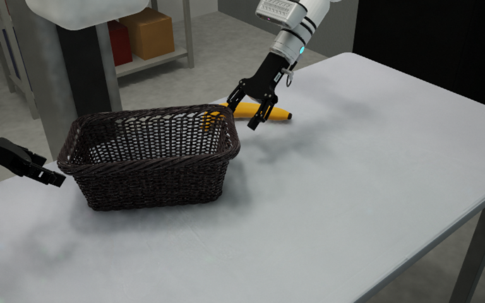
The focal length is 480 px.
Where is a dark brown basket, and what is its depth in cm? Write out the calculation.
Pixel: (119, 179)
Opposite edges: (58, 165), (239, 151)
Span in pixels = √((239 − 58)² + (165 − 151)²) = 182 px
Actual span ≈ 28.3 cm
Depth = focal length × actual span ÷ span in pixels = 480 × 28.3 ÷ 182 = 74.6 cm
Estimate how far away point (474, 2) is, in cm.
176.3
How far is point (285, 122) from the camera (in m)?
1.043
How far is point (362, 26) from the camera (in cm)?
221.1
